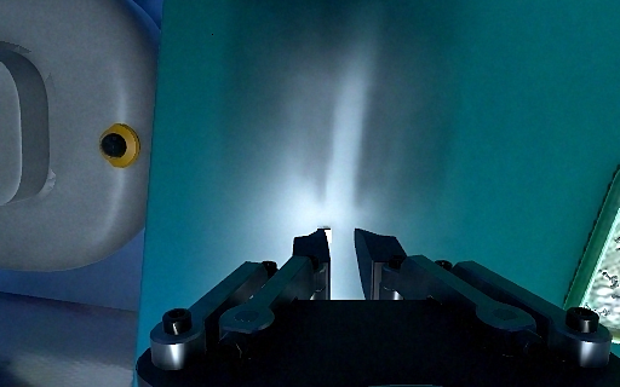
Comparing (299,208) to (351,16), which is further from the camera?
(299,208)

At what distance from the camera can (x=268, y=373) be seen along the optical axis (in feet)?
0.252

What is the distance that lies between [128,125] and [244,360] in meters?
0.701

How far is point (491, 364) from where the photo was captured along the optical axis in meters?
0.079

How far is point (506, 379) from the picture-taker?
7.5 centimetres

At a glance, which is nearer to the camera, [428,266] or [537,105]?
[428,266]

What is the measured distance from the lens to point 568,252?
0.219 metres

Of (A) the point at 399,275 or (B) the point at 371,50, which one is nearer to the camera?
(A) the point at 399,275

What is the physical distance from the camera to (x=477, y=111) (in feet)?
0.663

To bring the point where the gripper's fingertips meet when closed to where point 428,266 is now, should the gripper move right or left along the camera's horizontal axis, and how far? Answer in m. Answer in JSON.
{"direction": "right", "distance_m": 0.017}

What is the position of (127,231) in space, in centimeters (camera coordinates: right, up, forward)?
(-33.3, -7.0, 77.5)

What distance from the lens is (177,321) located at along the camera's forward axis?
78mm

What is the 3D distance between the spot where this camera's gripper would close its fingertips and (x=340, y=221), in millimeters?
18

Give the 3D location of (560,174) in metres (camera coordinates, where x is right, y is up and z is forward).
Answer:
(0.123, 0.009, 0.209)

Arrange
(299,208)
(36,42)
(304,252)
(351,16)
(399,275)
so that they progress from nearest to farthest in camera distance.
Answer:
(399,275) → (304,252) → (351,16) → (299,208) → (36,42)

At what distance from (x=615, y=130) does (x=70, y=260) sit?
0.822 meters

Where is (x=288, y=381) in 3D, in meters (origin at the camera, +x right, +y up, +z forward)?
(-0.004, -0.033, 0.074)

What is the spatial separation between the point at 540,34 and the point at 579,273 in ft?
0.395

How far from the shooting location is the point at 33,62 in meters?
0.659

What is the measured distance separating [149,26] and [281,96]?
686 mm

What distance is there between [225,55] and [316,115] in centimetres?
5.0

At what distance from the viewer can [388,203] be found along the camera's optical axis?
0.213 meters

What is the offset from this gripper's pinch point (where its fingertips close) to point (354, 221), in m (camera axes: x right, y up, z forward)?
(0.009, 0.005, 0.018)

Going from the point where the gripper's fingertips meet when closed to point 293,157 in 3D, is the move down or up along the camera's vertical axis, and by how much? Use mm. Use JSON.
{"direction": "up", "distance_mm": 36}

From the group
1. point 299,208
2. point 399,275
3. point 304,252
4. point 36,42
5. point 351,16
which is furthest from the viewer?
point 36,42

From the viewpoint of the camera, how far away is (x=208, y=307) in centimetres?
8.8
